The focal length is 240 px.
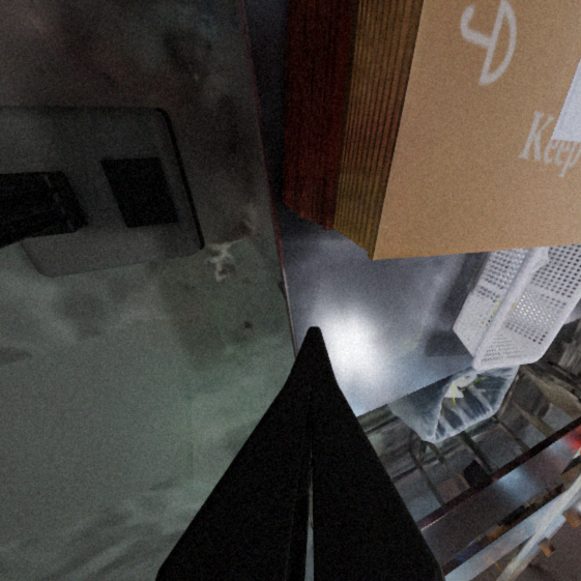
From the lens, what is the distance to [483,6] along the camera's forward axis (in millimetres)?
99

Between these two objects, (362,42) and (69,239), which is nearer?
(362,42)

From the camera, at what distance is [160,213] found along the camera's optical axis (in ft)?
2.752

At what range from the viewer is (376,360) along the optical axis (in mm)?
615

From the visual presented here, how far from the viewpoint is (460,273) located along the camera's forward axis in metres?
0.542

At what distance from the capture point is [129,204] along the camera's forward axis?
2.659 ft

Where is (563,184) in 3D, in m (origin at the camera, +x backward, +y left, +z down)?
(-0.176, -0.257, -0.099)

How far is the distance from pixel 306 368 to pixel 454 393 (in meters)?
1.462

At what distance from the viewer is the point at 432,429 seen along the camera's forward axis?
104.6 cm

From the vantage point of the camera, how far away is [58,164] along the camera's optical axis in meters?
0.737

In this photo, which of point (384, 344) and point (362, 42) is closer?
point (362, 42)

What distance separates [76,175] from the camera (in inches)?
29.79

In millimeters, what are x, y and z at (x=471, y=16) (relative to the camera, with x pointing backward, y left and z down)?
(-100, -99, -148)

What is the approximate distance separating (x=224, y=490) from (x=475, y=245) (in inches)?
9.11

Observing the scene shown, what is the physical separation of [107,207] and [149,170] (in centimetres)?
17.5

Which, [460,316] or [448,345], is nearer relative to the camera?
[460,316]

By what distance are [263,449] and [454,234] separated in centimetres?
19.5
